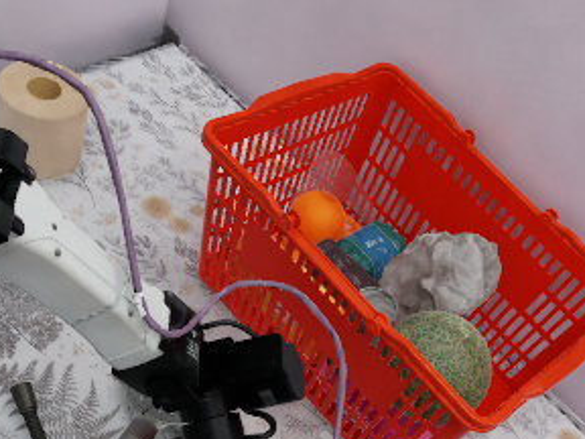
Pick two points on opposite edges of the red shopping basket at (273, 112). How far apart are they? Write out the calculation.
Actual size ≈ 45.2 cm
Edge pixels: (253, 103), (521, 405)
Apparent size = √((521 − 253)² + (405 − 103)²) = 404 px
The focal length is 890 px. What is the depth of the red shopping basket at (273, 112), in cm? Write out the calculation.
Distance = focal length × actual size / apparent size = 890 × 45.2 / 404 = 99.6 cm
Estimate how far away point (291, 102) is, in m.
1.040
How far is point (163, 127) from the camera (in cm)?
127.3
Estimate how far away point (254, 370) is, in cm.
80.0
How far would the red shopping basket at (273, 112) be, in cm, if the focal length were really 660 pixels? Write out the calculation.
Distance = focal length × actual size / apparent size = 660 × 45.2 / 404 = 73.8 cm
